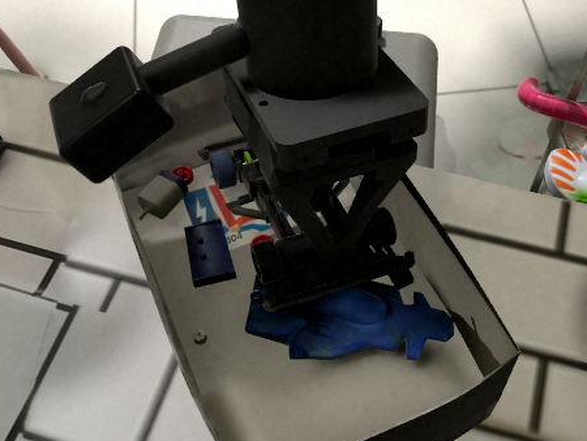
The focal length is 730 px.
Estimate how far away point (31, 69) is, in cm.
106.0
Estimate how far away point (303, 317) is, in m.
0.375
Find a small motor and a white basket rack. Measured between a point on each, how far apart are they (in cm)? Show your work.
Small motor: pixel (167, 192), depth: about 42.2 cm
White basket rack: pixel (583, 67), depth: about 86.8 cm
Gap in the image plane: about 42.6 cm
Depth gap = 86.8 - 42.2 = 44.6 cm
Straight-line distance = sqrt(gap in the image plane^2 + depth gap^2) = sqrt(42.6^2 + 44.6^2) = 61.7 cm
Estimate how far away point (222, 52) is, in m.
0.290
